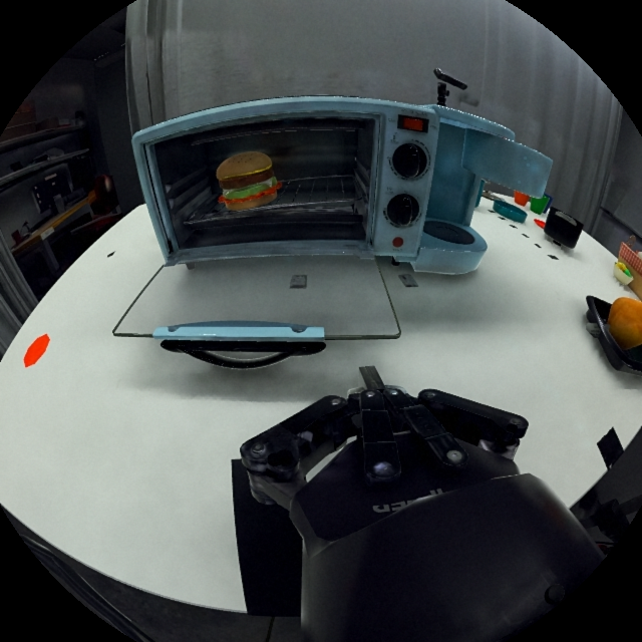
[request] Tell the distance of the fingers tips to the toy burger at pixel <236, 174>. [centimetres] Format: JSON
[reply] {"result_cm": 24.4}
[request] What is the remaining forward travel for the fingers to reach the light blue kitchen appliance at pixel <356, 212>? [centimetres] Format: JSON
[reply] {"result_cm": 23.0}
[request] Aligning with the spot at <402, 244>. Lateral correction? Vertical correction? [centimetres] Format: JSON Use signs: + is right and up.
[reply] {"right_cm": 6.3, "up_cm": 10.4}
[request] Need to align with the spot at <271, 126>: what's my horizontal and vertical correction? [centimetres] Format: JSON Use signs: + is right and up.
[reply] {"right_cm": -9.2, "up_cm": 25.8}
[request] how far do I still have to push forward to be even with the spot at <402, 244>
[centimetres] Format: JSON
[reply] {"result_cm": 12.7}
